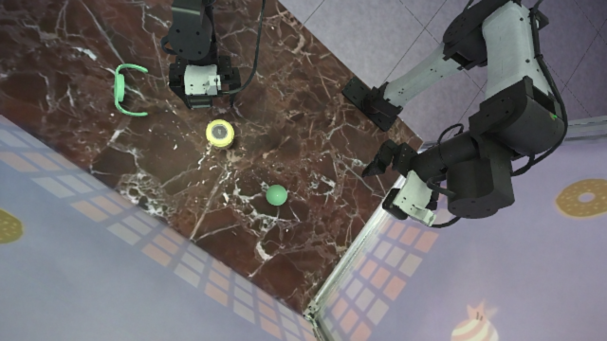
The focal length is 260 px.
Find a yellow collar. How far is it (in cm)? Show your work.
Position in the image: (228, 124)
Edge pixels: (210, 123), (229, 142)
Apparent size = sqrt((229 - 210)**2 + (142 - 123)**2) = 27 px
True size ~ 6.2 cm
Depth = focal length * true size / apparent size = 260 * 6.2 / 27 = 59.7 cm
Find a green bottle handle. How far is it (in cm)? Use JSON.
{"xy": [120, 92], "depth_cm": 62.8}
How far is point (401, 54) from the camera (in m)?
1.737
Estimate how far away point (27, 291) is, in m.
0.300
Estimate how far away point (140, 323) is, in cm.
37.1
